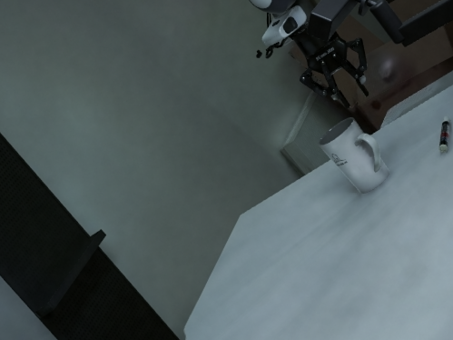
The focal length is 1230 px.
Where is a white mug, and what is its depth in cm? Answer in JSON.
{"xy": [349, 136], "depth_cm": 231.7}
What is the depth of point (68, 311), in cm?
263.9
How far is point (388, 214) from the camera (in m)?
2.186
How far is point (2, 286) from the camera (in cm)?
252.2
